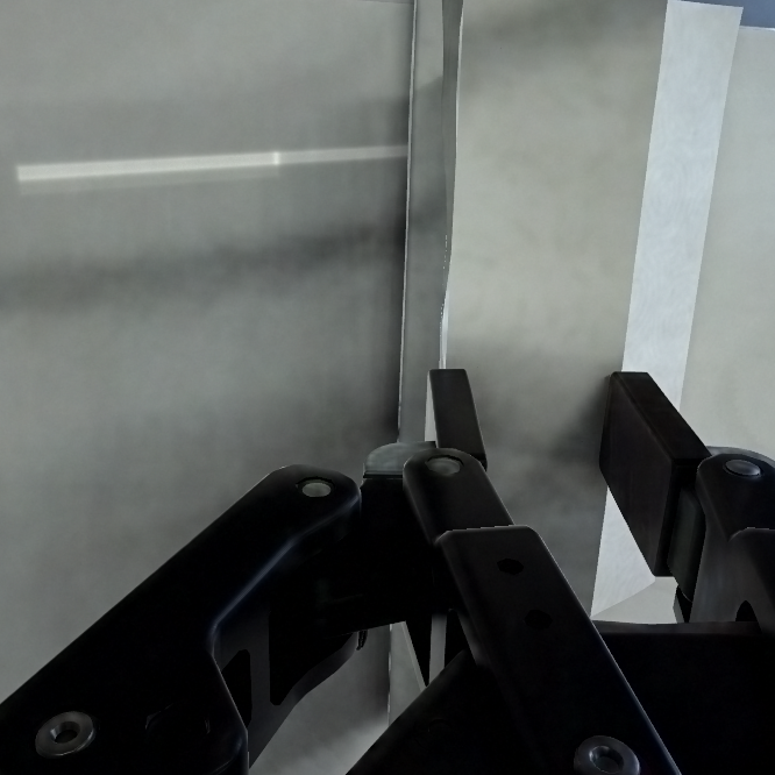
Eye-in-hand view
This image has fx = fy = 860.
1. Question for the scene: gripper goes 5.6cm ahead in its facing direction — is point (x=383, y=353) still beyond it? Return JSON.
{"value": true}
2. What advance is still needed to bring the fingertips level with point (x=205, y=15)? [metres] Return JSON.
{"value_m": 0.090}
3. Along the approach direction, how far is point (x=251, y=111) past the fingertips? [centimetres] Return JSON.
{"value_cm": 9.7}
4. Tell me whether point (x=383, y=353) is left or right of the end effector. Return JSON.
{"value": "left"}
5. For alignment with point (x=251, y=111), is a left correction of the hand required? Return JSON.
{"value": true}
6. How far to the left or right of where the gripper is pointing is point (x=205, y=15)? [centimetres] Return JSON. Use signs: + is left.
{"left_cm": 7.4}
